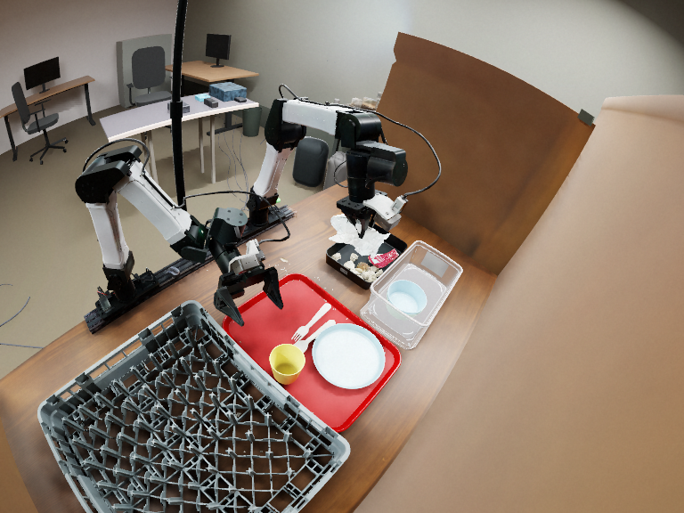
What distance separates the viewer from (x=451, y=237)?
3.834 ft

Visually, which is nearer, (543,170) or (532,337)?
(532,337)

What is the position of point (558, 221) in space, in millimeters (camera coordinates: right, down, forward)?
(557, -90, 618)

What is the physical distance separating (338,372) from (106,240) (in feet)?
2.046

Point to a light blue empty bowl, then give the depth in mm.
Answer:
(407, 290), 889 mm

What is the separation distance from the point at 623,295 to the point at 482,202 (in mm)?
892

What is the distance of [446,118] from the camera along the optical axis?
0.958 m

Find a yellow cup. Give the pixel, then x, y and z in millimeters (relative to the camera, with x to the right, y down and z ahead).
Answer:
(289, 370), at (-124, 271, 665)

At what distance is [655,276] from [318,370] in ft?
2.139

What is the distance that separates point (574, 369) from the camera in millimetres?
219

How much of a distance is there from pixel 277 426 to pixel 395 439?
273 mm

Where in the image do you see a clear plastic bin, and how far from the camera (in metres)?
(435, 278), 0.995 metres

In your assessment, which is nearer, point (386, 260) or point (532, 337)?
point (532, 337)

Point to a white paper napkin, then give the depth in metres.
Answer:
(346, 231), 0.686 metres

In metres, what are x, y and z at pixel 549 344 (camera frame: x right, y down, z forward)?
(0.271, 0.115, 0.312)

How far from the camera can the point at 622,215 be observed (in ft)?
0.894

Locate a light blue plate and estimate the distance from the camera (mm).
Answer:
(359, 360), 722 mm

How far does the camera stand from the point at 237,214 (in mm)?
576

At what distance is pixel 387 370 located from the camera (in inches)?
28.30

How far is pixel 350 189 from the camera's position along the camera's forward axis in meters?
0.608

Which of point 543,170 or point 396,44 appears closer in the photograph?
point 543,170

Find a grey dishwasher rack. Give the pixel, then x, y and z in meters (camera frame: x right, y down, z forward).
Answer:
(56, 424), at (-0.626, 0.368, 0.355)

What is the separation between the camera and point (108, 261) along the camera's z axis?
53.6cm
